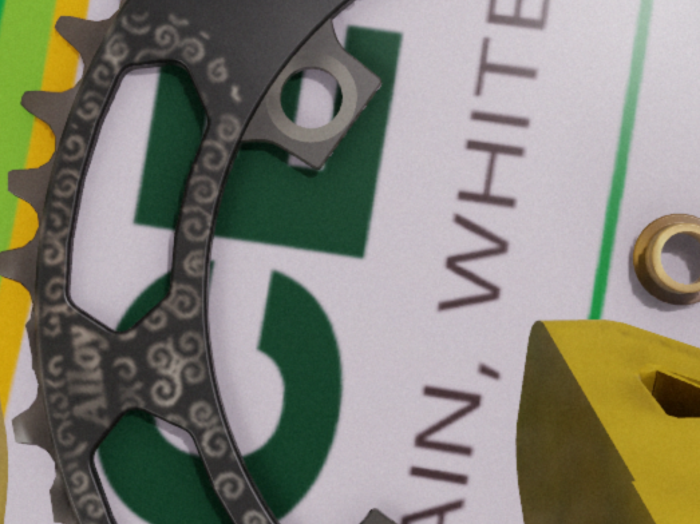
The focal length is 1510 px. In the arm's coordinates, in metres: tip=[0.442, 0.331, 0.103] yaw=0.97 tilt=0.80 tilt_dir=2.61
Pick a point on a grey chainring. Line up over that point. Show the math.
Grey chainring: pixel (162, 358)
Going straight down, the gripper lands at: (315, 351)
Offset right in the image ≈ -0.022 m
Offset up in the image ≈ 0.000 m
Image right, in the arm's axes = (cos(yaw), sin(yaw)) = (cos(0.97), sin(0.97)) = (0.565, 0.825)
Image up, in the arm's axes = (-sin(yaw), cos(yaw)) = (-0.825, 0.565)
Move = offset right × image right + offset up × image up = -0.022 × (0.565, 0.825) + 0.000 × (-0.825, 0.565) = (-0.012, -0.018) m
Target = tip + move = (0.442, 0.331) + (-0.012, -0.018) = (0.430, 0.313) m
Length of the move = √((-0.012)² + (-0.018)²) = 0.022 m
Lined up to begin with (within 0.02 m)? 0.022 ≥ 0.02, so no
